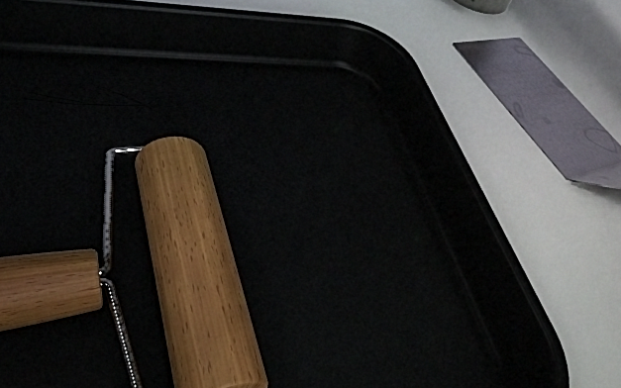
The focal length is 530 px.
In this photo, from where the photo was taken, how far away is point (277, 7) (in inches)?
13.70

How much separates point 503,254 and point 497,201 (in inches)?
2.46

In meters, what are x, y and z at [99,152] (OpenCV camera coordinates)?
(-0.094, -0.018, 0.241)

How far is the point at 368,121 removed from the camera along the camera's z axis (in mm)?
299

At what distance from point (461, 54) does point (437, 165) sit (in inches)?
5.28

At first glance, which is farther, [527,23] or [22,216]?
[527,23]

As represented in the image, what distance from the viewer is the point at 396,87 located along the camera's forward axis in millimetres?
306

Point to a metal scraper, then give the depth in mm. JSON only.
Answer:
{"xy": [561, 124], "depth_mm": 345}

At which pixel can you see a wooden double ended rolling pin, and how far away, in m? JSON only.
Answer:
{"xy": [182, 189], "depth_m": 0.203}

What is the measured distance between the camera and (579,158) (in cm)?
32.7

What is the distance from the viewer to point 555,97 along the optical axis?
363mm

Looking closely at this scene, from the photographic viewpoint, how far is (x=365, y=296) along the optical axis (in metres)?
0.228

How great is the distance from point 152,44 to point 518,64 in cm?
25.3

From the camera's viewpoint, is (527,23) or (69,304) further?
(527,23)

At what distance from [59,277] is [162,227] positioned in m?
0.037

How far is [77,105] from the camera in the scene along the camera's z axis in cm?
25.4

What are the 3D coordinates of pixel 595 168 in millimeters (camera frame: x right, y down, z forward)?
(180, -16, 324)

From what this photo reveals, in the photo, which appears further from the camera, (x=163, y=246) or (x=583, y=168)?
(x=583, y=168)

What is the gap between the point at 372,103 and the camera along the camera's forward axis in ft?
1.014
